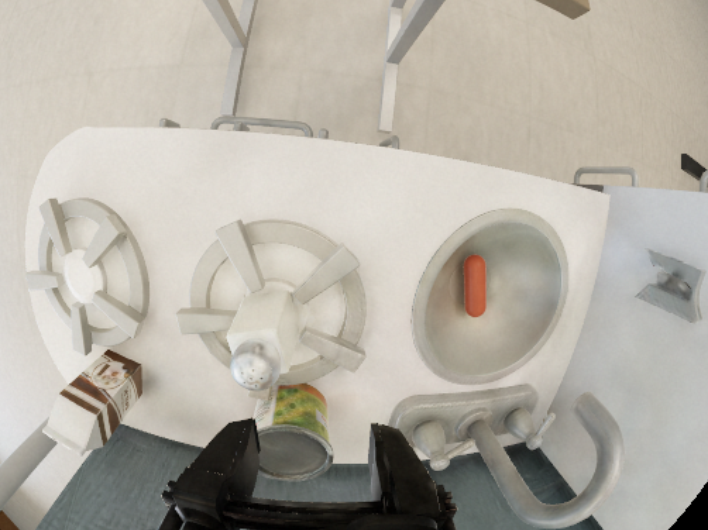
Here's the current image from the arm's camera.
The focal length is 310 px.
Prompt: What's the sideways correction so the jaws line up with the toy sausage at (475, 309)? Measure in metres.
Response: 0.143 right

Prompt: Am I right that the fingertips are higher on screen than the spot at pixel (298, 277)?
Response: No

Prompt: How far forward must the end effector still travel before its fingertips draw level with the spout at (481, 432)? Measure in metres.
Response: 0.090

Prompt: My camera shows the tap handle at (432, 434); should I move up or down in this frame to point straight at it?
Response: down

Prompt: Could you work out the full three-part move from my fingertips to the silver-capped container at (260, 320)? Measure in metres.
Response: 0.032 left, 0.037 up and 0.054 forward

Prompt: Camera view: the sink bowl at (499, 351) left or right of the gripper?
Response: right

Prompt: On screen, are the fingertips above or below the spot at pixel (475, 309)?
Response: Below

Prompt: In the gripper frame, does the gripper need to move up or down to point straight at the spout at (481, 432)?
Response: down

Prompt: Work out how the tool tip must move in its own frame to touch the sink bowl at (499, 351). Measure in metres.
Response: 0.172 right, 0.042 down and 0.145 forward

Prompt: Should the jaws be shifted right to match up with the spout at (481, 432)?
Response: Yes

